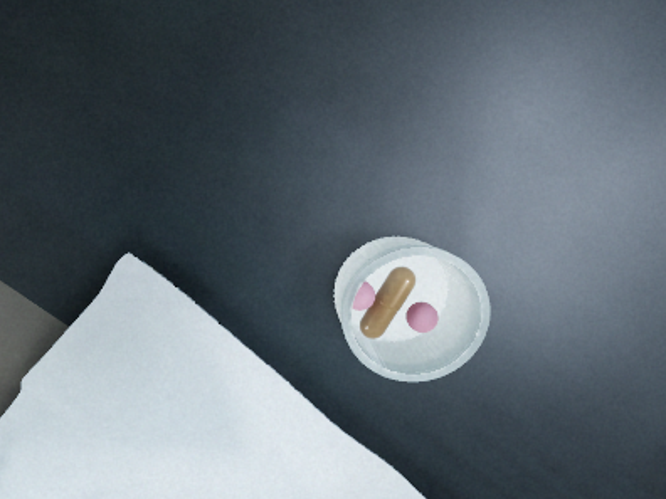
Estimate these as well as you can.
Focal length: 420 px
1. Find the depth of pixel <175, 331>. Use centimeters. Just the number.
11.1
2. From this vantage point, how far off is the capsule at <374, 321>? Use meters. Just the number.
0.111
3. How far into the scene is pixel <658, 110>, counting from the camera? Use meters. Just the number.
0.119
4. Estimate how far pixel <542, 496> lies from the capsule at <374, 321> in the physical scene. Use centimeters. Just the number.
7.9
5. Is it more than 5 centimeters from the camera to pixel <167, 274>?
Yes.
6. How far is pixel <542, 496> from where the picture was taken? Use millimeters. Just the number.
136
